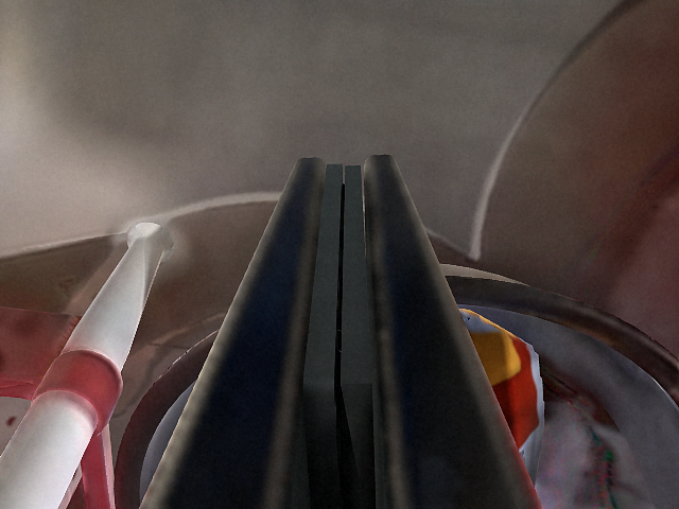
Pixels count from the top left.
The spot at (87, 387) appears at a camera distance of 10 in.
Of the spot at (186, 393) and the spot at (348, 411), the one with the larger depth is the spot at (186, 393).
Out of the spot at (309, 159) and the spot at (634, 466), closest to the camera is the spot at (309, 159).
